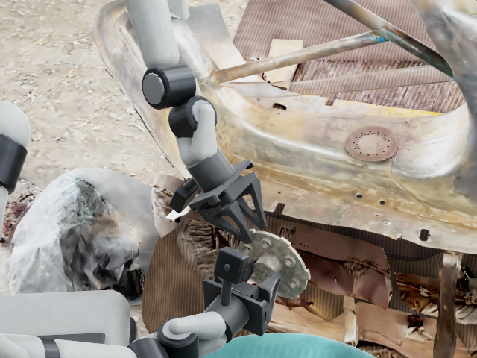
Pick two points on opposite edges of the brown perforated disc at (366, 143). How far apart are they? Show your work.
True size ≈ 9.4 cm
Endpoints: (345, 143), (399, 143)
Apparent size = 399 - 345 = 54 px
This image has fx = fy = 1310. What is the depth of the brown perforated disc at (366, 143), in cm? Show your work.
Depth = focal length * true size / apparent size = 1310 * 9.4 / 54 = 228.0 cm
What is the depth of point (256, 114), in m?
2.390
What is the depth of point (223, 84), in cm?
237.3
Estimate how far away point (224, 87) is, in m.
2.376
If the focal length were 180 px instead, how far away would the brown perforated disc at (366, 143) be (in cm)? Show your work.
Depth = focal length * true size / apparent size = 180 * 9.4 / 54 = 31.3 cm
